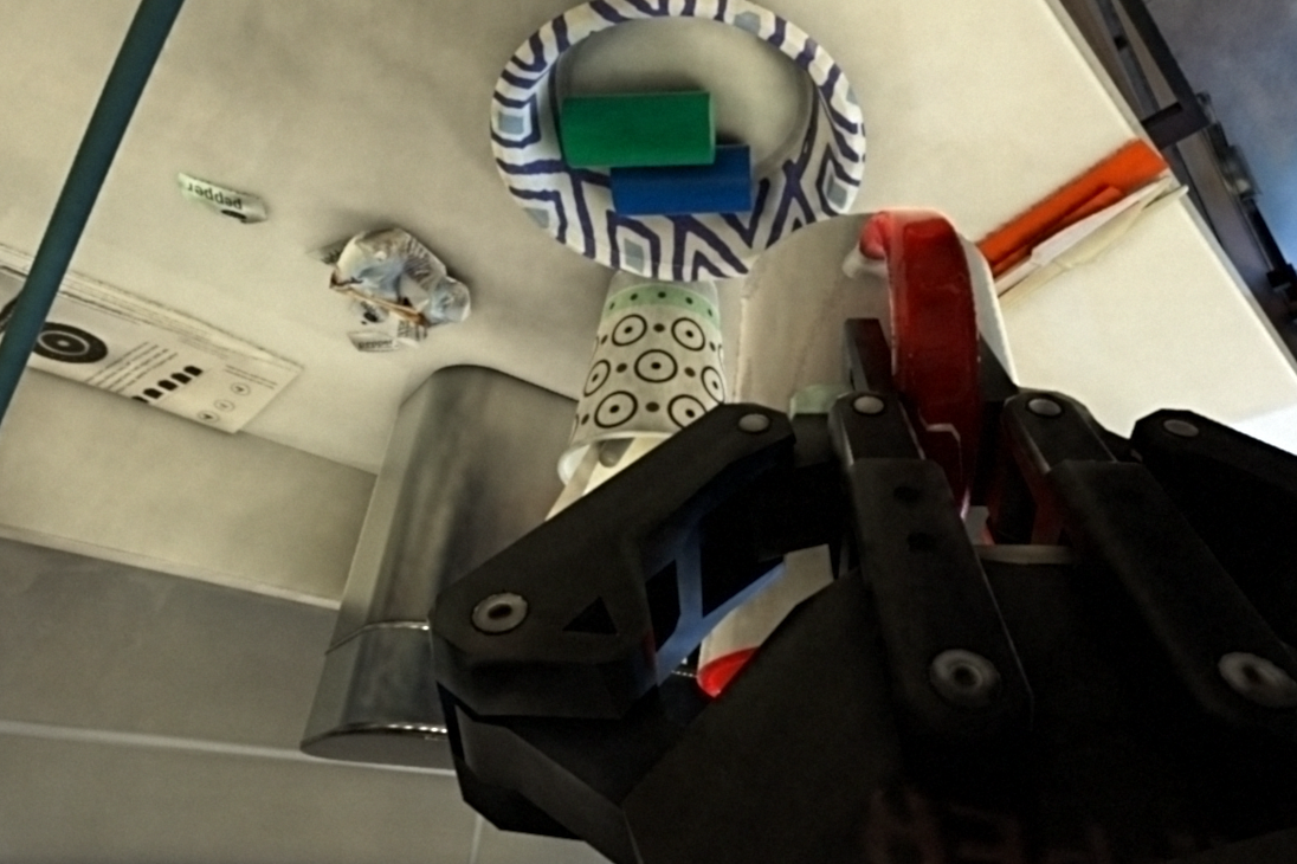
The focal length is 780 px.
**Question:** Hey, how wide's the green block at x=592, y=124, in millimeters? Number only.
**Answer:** 29

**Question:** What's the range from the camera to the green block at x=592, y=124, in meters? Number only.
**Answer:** 0.315

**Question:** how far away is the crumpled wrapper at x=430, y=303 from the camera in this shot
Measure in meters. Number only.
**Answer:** 0.405

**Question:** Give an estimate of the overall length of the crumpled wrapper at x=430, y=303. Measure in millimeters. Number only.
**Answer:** 67

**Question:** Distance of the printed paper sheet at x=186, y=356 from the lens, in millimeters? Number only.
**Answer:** 495

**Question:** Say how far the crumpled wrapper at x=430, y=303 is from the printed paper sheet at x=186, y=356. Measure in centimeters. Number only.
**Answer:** 21.2

